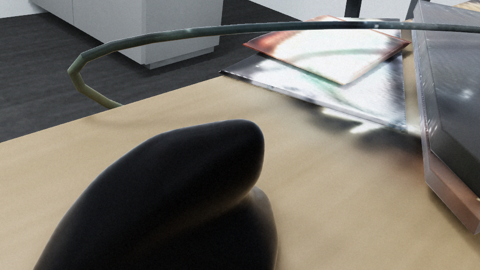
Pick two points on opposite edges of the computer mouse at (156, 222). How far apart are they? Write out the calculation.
True size ≈ 9.1 cm
Edge pixels: (44, 246), (269, 200)
Apparent size = √((269 − 44)² + (246 − 200)²) = 230 px
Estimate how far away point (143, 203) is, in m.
0.14
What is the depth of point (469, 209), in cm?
21.5
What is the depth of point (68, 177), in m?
0.22
